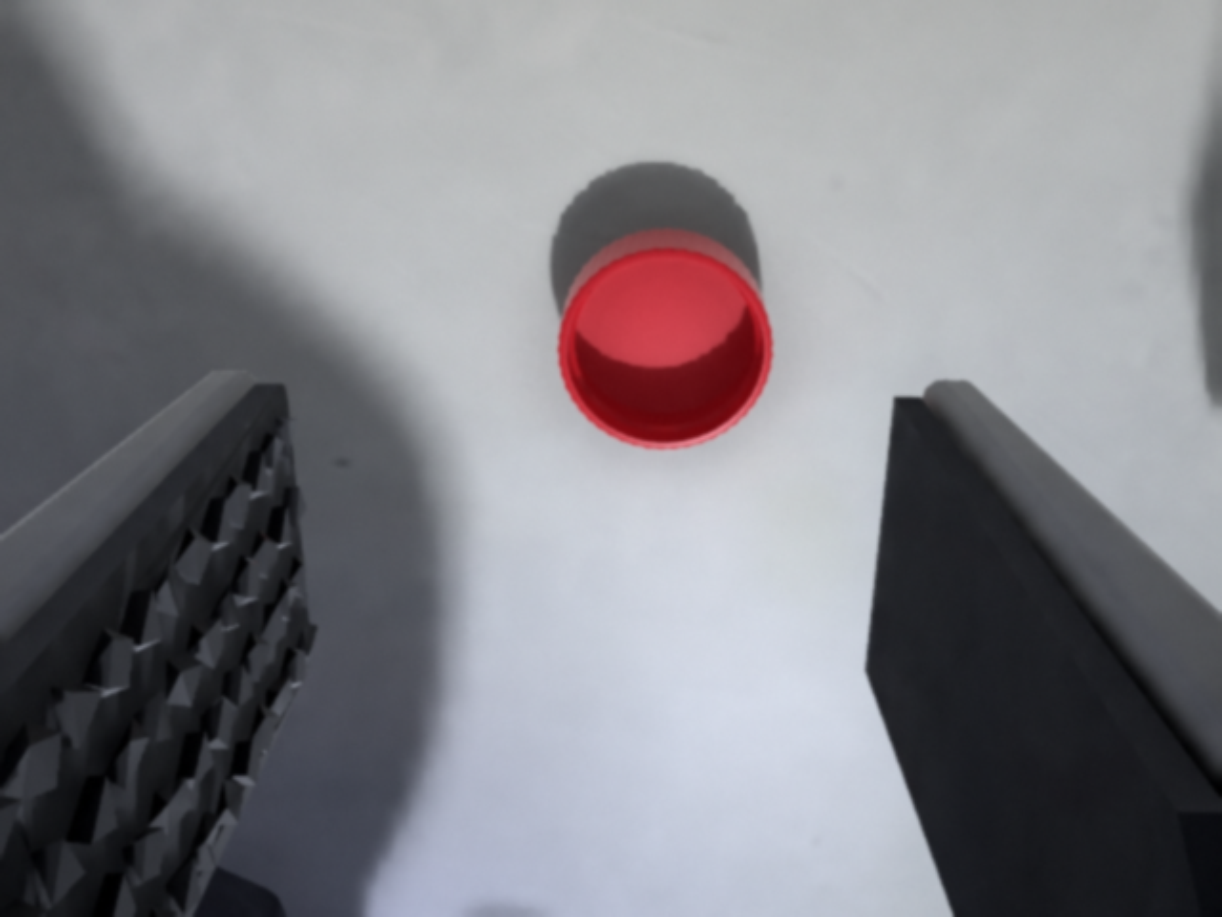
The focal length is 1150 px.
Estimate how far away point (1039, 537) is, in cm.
6.4
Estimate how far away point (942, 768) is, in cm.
7.3
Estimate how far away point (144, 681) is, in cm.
6.2
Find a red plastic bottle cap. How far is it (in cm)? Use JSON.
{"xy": [644, 314], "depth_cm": 17.1}
